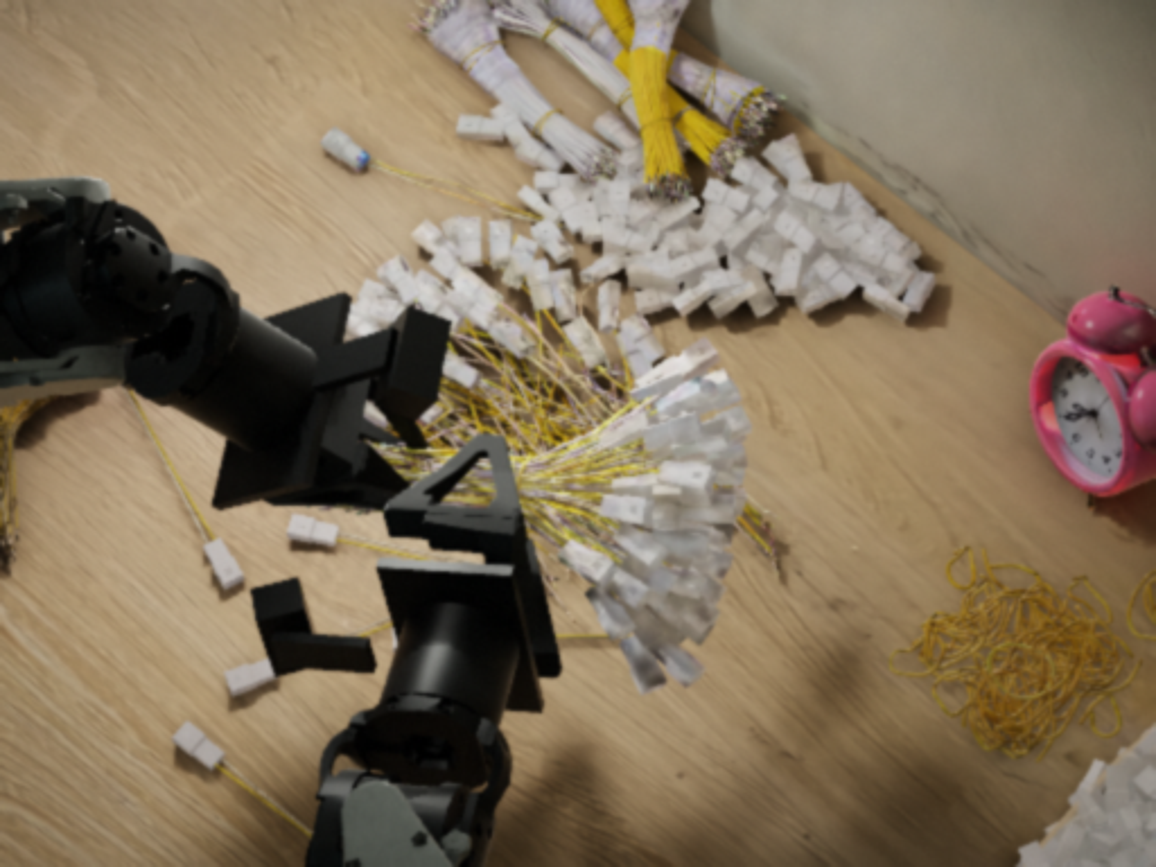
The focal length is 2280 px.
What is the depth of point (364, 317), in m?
1.297
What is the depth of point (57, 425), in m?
1.284
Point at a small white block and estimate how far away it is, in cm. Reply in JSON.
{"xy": [536, 147], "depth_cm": 136.4}
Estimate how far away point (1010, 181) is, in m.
1.293
